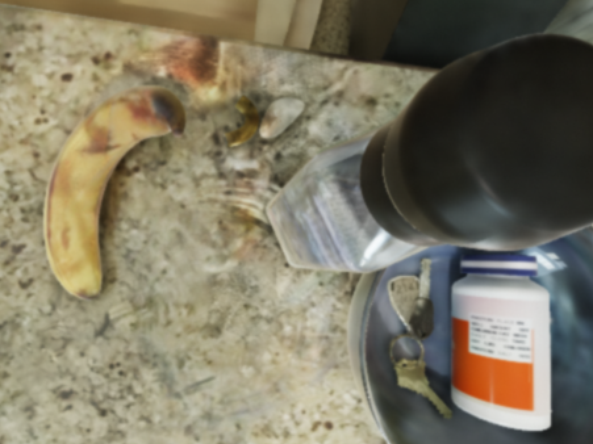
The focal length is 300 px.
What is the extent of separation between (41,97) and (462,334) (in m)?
0.352

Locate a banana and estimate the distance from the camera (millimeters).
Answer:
(155, 107), 186 millimeters

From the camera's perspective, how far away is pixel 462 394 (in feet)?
0.741

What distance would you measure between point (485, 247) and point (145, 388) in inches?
8.83

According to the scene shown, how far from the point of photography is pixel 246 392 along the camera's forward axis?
0.217 m

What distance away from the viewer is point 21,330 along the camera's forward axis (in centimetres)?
17.3

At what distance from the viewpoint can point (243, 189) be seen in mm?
237

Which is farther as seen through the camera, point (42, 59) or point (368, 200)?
point (42, 59)

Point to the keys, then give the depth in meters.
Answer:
[420, 319], 0.246 meters

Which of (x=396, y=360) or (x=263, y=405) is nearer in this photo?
(x=263, y=405)

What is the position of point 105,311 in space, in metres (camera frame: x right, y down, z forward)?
(-0.146, 0.068, 0.193)

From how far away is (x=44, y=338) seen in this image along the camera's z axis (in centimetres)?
17.7

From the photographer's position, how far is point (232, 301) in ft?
0.730

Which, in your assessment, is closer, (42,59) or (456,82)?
(456,82)

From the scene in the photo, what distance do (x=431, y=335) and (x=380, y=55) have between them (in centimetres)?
25.6

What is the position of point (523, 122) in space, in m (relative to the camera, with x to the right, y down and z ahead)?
(0.045, -0.020, 0.080)

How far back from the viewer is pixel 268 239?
0.779ft

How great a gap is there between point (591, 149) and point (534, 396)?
7.48 inches

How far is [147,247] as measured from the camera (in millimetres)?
208
